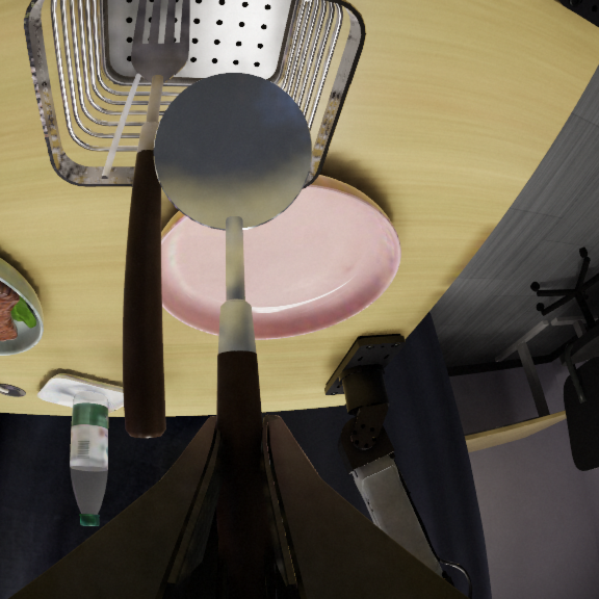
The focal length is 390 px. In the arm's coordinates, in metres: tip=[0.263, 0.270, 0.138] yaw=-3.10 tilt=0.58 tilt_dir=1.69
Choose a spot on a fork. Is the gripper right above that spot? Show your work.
Fork: at (144, 326)
Spot straight below the gripper: (221, 80)
Error right in the picture: about -0.029 m
Error up in the picture: about -0.005 m
Picture right, in the arm's axes = (cos(yaw), sin(yaw)) = (cos(-3.10), sin(-3.10)) = (-0.999, -0.042)
Picture up, in the arm's axes = (-sin(yaw), cos(yaw)) = (0.042, -0.999)
Move = error right * picture right + error up * picture up = -0.029 * (-0.999, -0.042) + (-0.005) * (0.042, -0.999) = (0.029, 0.006) m
Target = tip + move = (0.263, 0.270) + (0.029, 0.006) = (0.292, 0.276) m
Distance to move = sqrt(0.029^2 + 0.006^2) = 0.030 m
Lined up (within 0.02 m)? 0.030 >= 0.02, so no
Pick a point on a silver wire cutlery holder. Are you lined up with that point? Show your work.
Silver wire cutlery holder: at (111, 31)
Spot straight below the gripper: (221, 80)
Error right in the picture: about -0.054 m
Error up in the picture: about 0.041 m
Picture right, in the arm's axes = (cos(yaw), sin(yaw)) = (cos(-3.10), sin(-3.10)) = (-0.999, -0.042)
Picture up, in the arm's axes = (-sin(yaw), cos(yaw)) = (0.042, -0.999)
Move = error right * picture right + error up * picture up = -0.054 * (-0.999, -0.042) + 0.041 * (0.042, -0.999) = (0.056, -0.039) m
Target = tip + move = (0.263, 0.270) + (0.056, -0.039) = (0.319, 0.231) m
Distance to move = sqrt(0.056^2 + (-0.039)^2) = 0.068 m
Lined up (within 0.02 m)? 0.068 >= 0.02, so no
